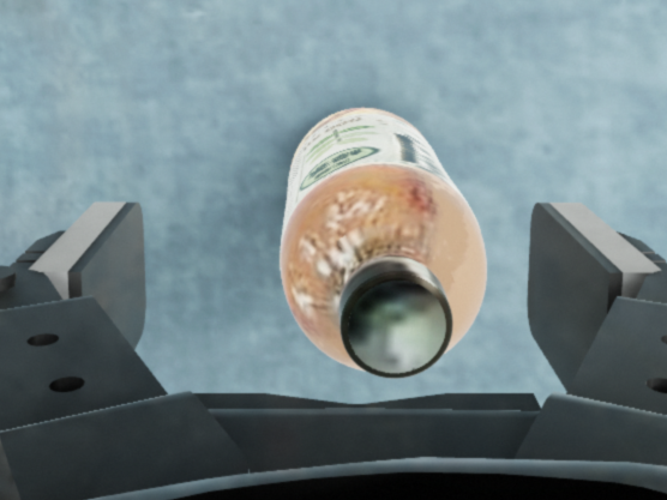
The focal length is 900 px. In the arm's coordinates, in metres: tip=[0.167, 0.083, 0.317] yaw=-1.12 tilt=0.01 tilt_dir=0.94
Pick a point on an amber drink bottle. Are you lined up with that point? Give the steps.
Amber drink bottle: pixel (379, 181)
Where the gripper would land: (324, 78)
Error right in the picture ≈ 0.015 m
Error up in the picture ≈ -0.014 m
Picture right, in the arm's axes = (cos(yaw), sin(yaw)) = (cos(-1.12), sin(-1.12)) = (0.436, -0.900)
Picture up, in the arm's axes = (-sin(yaw), cos(yaw)) = (0.900, 0.436)
Move = error right · picture right + error up · picture up = 0.015 · (0.436, -0.900) + (-0.014) · (0.900, 0.436) = (-0.006, -0.020) m
New position = tip + move = (0.167, 0.083) + (-0.006, -0.020) = (0.161, 0.063) m
Distance to move = √((-0.006)² + (-0.020)²) = 0.021 m
Lined up (within 0.02 m)? 0.021 ≥ 0.02, so no
